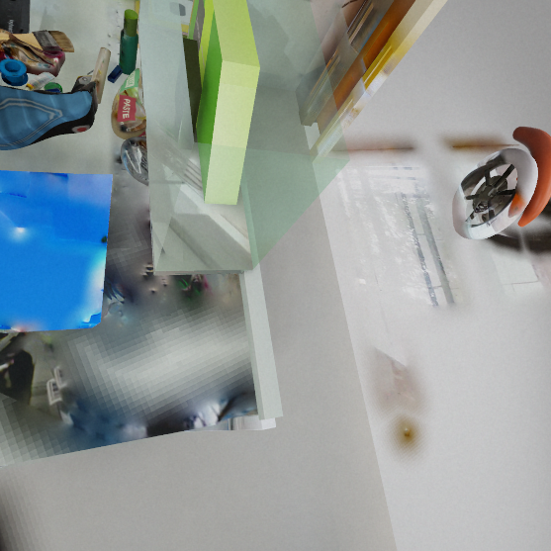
the green bottle at x=125, y=58–pixel x=19, y=271 distance (centimetres) ... 46.5
the green bottle at x=125, y=58 depth value (centimetres) ... 80.0
farther from viewpoint pixel x=137, y=550 vs pixel x=195, y=95 ... pixel x=137, y=550
